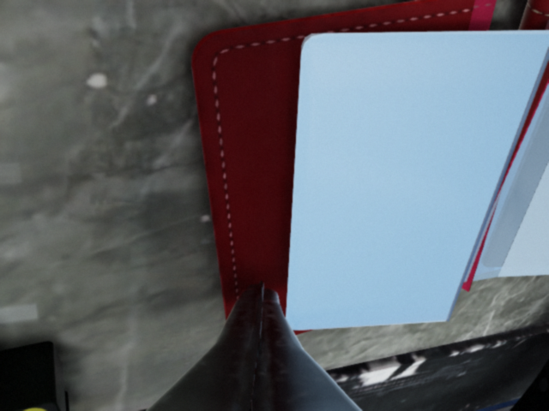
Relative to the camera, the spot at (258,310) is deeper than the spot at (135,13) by 2.5 centimetres.
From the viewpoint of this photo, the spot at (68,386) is 15.3 centimetres away.
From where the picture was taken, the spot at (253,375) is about 8.9 centimetres away.
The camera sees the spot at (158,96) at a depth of 10.6 centimetres.
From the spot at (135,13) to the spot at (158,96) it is 1.7 centimetres.
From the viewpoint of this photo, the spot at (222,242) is 13.4 centimetres away.
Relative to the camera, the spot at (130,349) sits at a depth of 15.3 centimetres.
